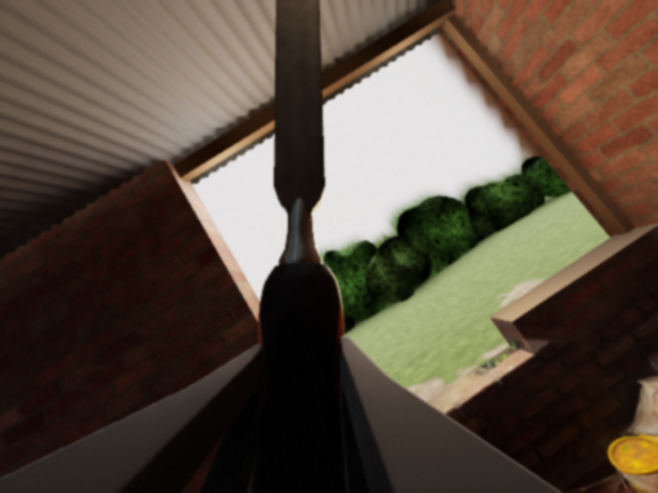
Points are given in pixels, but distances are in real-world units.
The segment joining the spot at pixel x=270, y=476 and the spot at pixel x=220, y=155 has a length of 1.92 m.
In this image, the depth of the spot at pixel x=94, y=72 is roughly 1.10 m.
The direct distance between the spot at pixel x=77, y=166 and the spot at pixel x=549, y=451 works out to 2.67 m.
In this image, the depth of the spot at pixel x=77, y=166 is roughly 1.40 m.
The distance from the camera to the spot at pixel x=228, y=444 is 0.07 m.
